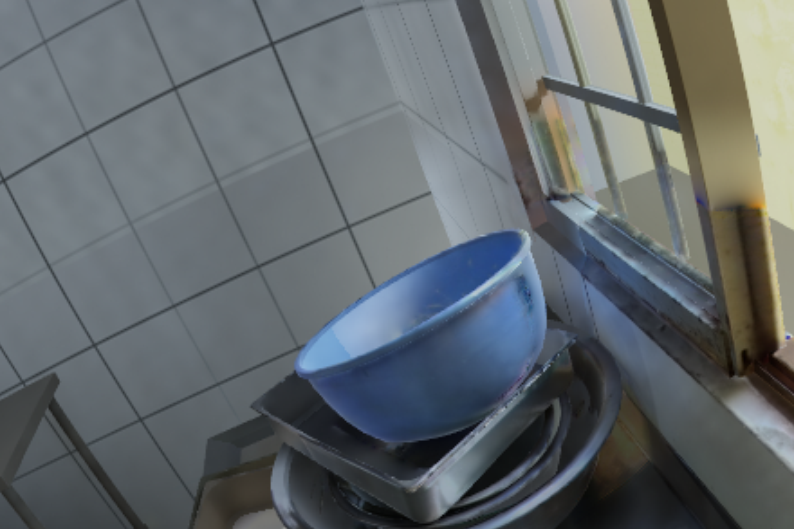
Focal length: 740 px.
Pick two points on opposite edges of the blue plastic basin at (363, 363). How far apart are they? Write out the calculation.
Actual size: about 25.9 cm
Edge pixels: (333, 407), (541, 289)
Size in pixels = sqrt((541 - 333)^2 + (407 - 289)^2) = 239 px
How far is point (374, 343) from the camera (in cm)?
98.7
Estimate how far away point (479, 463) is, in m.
0.81
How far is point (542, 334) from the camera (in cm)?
82.4
